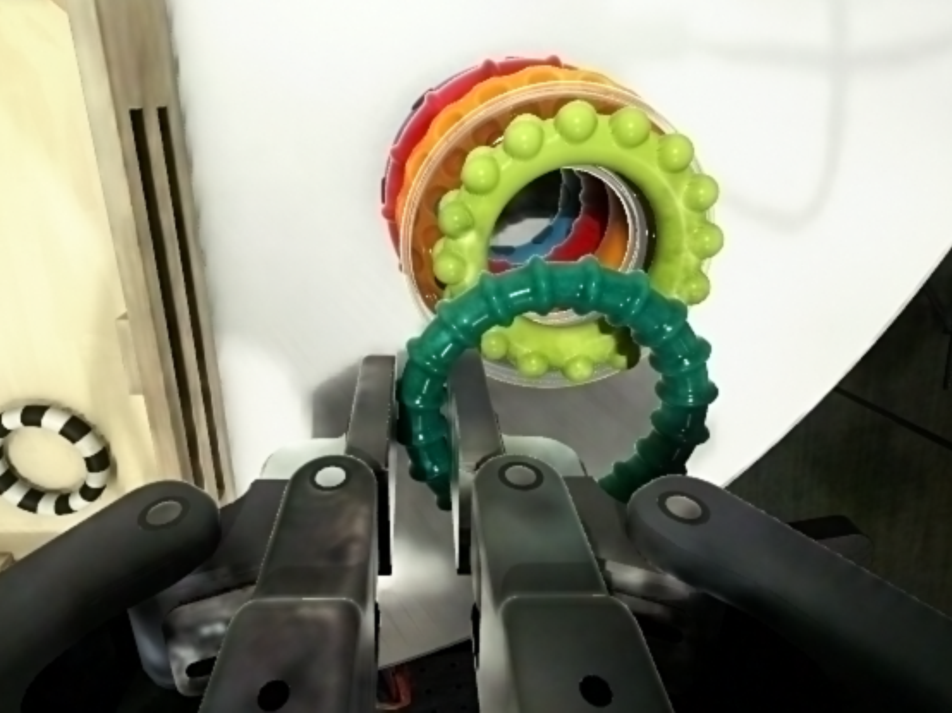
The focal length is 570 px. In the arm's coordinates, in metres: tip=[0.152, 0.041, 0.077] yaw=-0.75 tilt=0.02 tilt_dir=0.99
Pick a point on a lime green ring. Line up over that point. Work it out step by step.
Lime green ring: pixel (552, 148)
Spot straight below the gripper: (422, 320)
Offset right in the picture ≈ 0.029 m
Offset up in the picture ≈ 0.049 m
Picture right, in the arm's axes = (cos(yaw), sin(yaw)) = (cos(-0.75), sin(-0.75)) = (0.732, -0.682)
Picture up, in the arm's axes = (-sin(yaw), cos(yaw)) = (0.682, 0.732)
Move = offset right × picture right + offset up × picture up = 0.029 × (0.732, -0.682) + 0.049 × (0.682, 0.732) = (0.055, 0.016) m
New position = tip + move = (0.152, 0.041) + (0.055, 0.016) = (0.207, 0.057) m
Length of the move = √(0.055² + 0.016²) = 0.057 m
Already lined up (within 0.02 m)? 0.057 ≥ 0.02, so no
